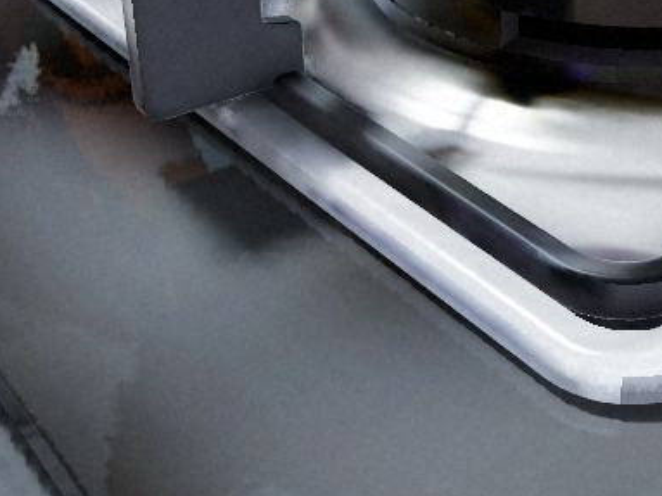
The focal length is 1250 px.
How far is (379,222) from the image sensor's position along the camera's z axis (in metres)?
0.19

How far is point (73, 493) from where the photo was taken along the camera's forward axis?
16.0 cm

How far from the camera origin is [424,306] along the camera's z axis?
0.18 metres

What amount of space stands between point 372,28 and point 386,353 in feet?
0.32

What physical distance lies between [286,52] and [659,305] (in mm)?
88

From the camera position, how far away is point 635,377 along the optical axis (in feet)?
0.52

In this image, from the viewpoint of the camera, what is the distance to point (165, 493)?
0.503 feet

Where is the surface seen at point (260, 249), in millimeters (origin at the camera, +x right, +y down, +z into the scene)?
(-11, 0, 196)

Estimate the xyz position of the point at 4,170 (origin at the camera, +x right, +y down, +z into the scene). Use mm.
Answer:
(-55, -14, 222)

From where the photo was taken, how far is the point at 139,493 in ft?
0.51

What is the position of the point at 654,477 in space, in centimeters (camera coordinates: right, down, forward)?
(3.9, 2.8, 14.9)

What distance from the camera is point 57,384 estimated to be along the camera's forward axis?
172mm

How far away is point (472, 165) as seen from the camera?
0.694 ft

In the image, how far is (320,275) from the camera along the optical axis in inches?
7.46

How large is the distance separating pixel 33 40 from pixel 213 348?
0.12 metres
